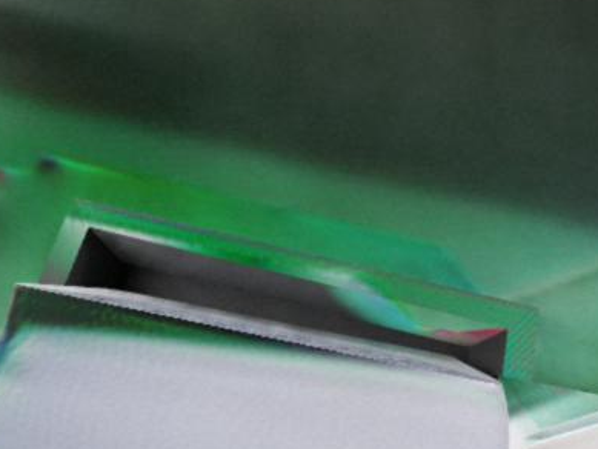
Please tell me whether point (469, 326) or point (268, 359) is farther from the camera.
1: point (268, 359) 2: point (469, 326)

2

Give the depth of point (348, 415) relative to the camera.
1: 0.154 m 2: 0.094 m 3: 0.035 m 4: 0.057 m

1

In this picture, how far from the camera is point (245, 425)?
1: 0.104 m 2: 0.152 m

2

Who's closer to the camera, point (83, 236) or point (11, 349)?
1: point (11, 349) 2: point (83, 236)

1

